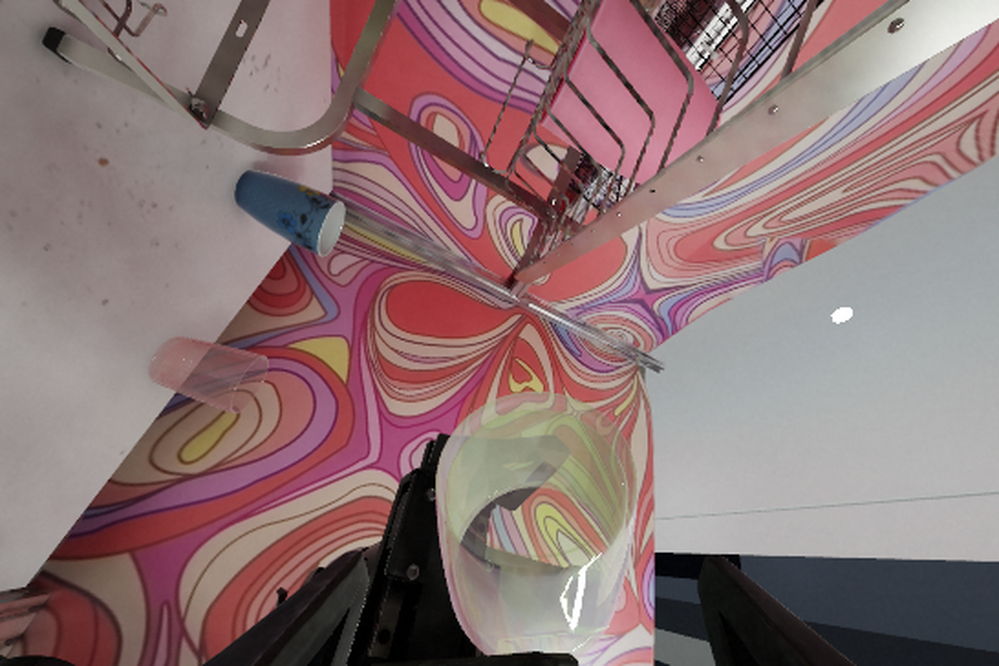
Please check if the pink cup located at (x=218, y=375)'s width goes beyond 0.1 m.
No
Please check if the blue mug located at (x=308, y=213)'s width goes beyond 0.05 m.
Yes
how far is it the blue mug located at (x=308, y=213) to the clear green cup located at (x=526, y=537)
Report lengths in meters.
0.510 m
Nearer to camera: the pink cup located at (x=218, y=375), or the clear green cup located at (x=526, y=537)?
The clear green cup
